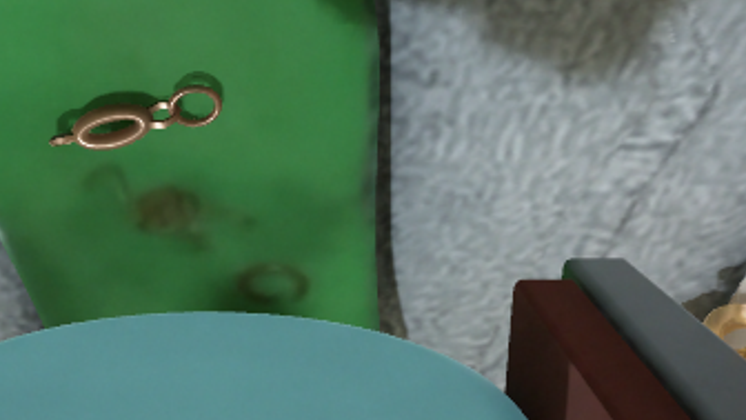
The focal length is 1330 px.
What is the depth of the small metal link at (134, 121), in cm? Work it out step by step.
Actual size ≈ 1.6 cm
Endpoints: (49, 142), (221, 100)
Apparent size = √((221 − 49)² + (142 − 100)²) = 177 px
Distance from the camera = focal length × actual size / apparent size = 1330 × 1.6 / 177 = 12.0 cm
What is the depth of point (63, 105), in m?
0.116
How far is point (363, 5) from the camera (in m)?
0.109
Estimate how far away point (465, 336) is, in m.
0.144
